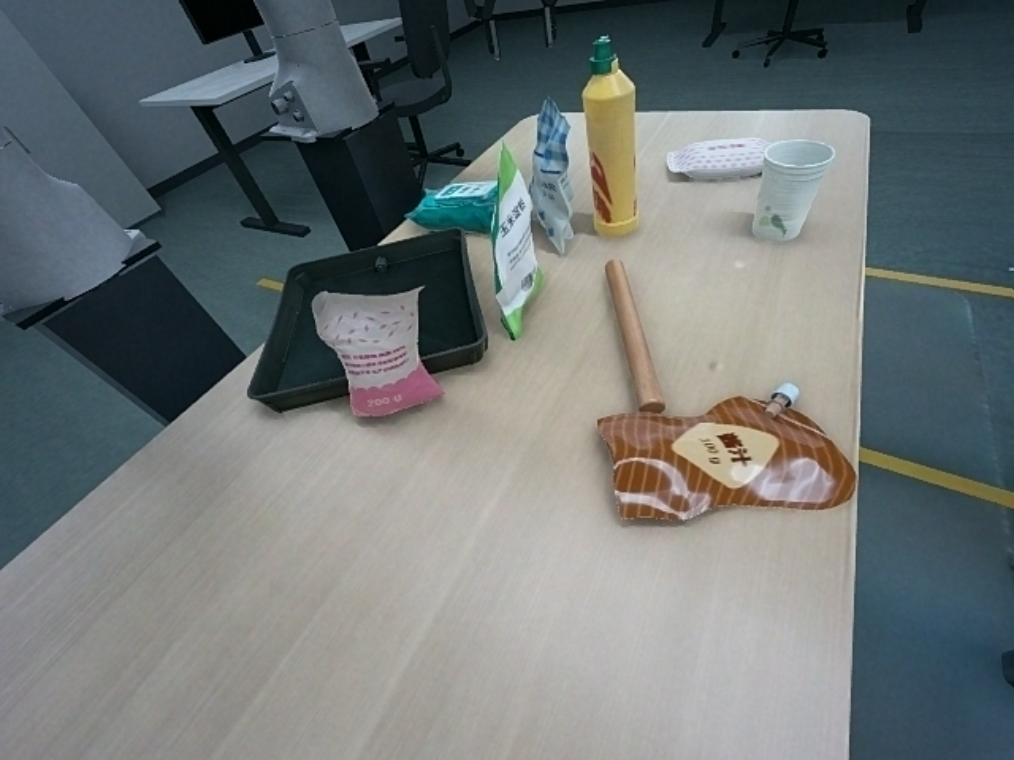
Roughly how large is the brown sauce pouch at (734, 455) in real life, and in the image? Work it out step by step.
True size ≈ 18.9 cm
Edges: (613, 463), (839, 449)
Apparent size = √((839 − 613)² + (463 − 449)²) = 226 px
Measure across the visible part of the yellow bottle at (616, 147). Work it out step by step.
True size ≈ 6.0 cm
Edges: (587, 148), (635, 147)
Apparent size = √((635 − 587)² + (148 − 147)²) = 48 px
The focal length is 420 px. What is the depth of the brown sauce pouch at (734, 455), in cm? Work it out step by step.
Distance = focal length × true size / apparent size = 420 × 18.9 / 226 = 35.1 cm
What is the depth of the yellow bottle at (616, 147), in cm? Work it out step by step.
Distance = focal length × true size / apparent size = 420 × 6.0 / 48 = 52.5 cm
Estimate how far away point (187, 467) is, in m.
0.474
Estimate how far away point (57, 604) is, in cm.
39.1
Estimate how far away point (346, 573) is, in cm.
36.4
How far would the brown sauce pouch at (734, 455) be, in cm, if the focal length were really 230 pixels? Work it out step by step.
Distance = focal length × true size / apparent size = 230 × 18.9 / 226 = 19.2 cm
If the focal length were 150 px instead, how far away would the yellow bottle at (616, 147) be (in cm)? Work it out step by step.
Distance = focal length × true size / apparent size = 150 × 6.0 / 48 = 18.8 cm
